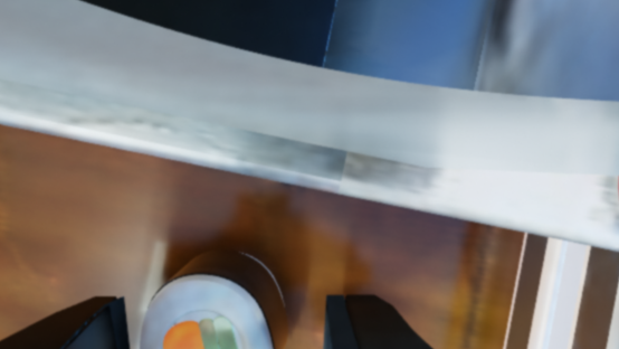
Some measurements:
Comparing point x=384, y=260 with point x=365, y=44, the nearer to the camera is point x=365, y=44.
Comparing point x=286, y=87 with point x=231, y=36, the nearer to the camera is point x=286, y=87.
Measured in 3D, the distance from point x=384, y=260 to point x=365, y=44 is 7 centimeters.
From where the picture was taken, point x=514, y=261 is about 12 centimeters away.
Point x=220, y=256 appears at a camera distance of 11 centimeters.
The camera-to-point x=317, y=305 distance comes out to 12 centimeters.
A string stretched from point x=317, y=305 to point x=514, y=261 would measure 6 centimeters.
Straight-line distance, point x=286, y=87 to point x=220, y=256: 9 centimeters.
